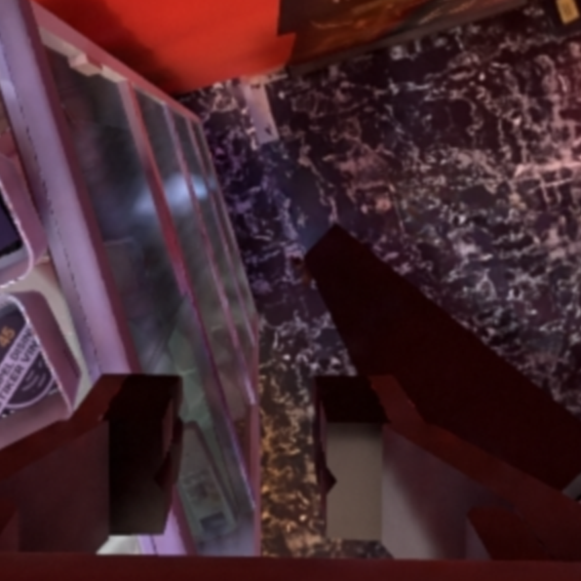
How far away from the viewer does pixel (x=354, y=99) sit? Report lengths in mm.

1163mm

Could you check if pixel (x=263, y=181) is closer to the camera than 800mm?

no

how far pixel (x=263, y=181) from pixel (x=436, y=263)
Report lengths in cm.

55.9cm

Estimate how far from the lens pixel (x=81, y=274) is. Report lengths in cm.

28.0cm

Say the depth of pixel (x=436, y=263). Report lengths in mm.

1342mm

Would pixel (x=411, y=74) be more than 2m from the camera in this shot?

no

